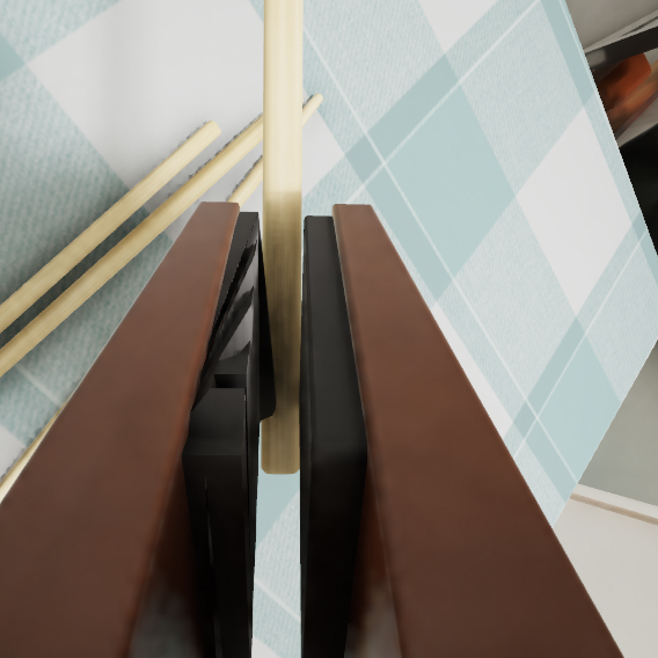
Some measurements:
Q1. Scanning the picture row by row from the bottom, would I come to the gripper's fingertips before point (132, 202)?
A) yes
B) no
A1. A

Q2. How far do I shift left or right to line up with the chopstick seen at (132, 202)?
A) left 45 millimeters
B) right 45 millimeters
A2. A

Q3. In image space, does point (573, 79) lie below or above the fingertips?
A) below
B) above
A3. B

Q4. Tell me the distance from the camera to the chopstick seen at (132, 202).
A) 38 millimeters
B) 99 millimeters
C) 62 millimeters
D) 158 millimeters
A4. D

